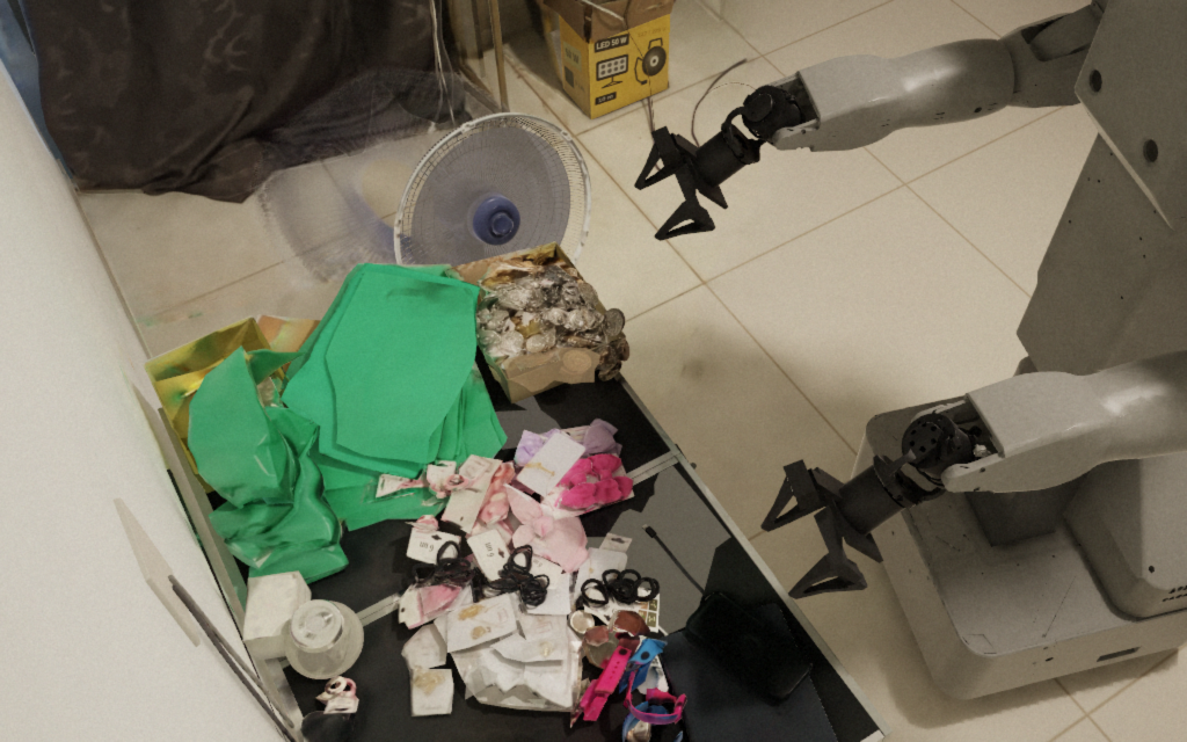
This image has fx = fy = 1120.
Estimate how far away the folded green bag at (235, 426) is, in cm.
154.8
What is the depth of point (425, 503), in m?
1.504
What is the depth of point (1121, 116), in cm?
123.6
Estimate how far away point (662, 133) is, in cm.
145.9
